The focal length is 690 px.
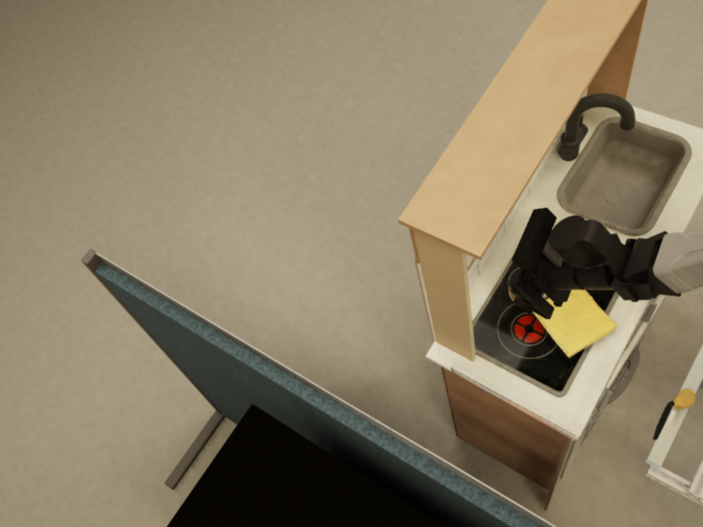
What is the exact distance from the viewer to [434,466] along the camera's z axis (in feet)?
3.297

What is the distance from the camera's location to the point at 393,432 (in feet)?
3.363

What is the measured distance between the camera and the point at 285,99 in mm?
2495

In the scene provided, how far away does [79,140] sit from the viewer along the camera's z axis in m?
2.593

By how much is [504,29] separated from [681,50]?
58.2cm

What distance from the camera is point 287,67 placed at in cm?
256.9

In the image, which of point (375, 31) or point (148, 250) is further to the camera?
point (375, 31)

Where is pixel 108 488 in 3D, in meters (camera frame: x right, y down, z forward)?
(-0.674, 0.624, 1.927)

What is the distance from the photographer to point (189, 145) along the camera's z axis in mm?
2476

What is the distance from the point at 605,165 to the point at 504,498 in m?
0.758

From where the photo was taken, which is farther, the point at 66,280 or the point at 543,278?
the point at 66,280

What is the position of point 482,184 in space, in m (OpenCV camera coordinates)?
(0.160, -0.096, 0.849)

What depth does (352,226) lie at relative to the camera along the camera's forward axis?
2183 mm

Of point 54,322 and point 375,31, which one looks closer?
point 54,322

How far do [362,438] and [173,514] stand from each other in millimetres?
1019

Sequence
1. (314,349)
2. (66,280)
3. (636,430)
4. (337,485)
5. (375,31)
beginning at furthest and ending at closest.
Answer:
(375,31) > (66,280) > (314,349) > (636,430) > (337,485)

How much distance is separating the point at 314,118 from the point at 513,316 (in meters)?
1.415

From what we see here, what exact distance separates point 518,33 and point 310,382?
1801 millimetres

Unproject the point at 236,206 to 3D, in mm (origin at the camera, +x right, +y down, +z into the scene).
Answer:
(-382, -188, 2307)

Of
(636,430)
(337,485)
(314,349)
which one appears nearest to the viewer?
(337,485)

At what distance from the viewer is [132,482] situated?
192.1 centimetres

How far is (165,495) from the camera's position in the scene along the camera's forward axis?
1887 mm

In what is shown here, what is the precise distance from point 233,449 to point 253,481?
2.35 inches
